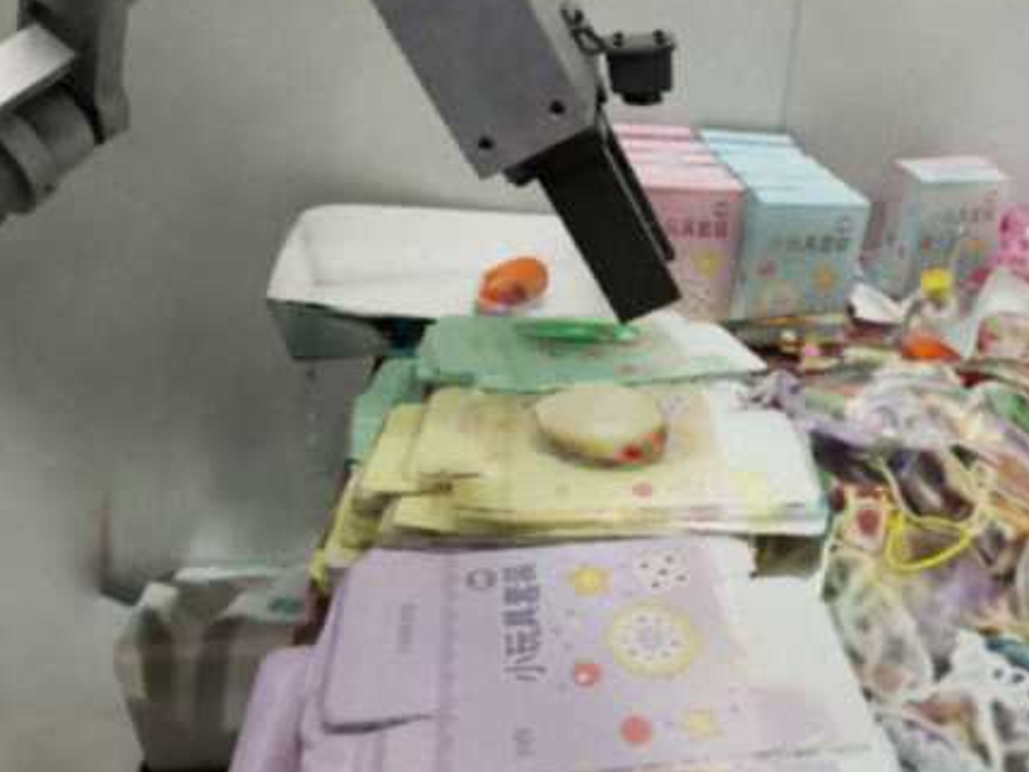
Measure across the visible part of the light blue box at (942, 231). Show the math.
True span ≈ 6.8 cm
Endpoints: (899, 223), (997, 242)
Span in pixels = sqrt((997 - 899)^2 + (242 - 223)^2) = 100 px
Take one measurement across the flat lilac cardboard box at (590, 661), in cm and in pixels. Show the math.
True span ≈ 14.8 cm
Endpoints: (322, 682), (835, 642)
Span in pixels = sqrt((835 - 322)^2 + (682 - 642)^2) = 515 px
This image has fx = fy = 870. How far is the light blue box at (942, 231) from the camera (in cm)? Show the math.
Depth = focal length * true span / span in pixels = 870 * 6.8 / 100 = 59.2 cm
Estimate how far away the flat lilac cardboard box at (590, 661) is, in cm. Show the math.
Depth = focal length * true span / span in pixels = 870 * 14.8 / 515 = 25.0 cm
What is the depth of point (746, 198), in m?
0.51
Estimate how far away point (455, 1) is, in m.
0.27
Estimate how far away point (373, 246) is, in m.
0.59
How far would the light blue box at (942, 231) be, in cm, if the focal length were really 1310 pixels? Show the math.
Depth = focal length * true span / span in pixels = 1310 * 6.8 / 100 = 89.1 cm
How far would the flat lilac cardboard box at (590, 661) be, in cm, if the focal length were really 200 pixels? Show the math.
Depth = focal length * true span / span in pixels = 200 * 14.8 / 515 = 5.7 cm
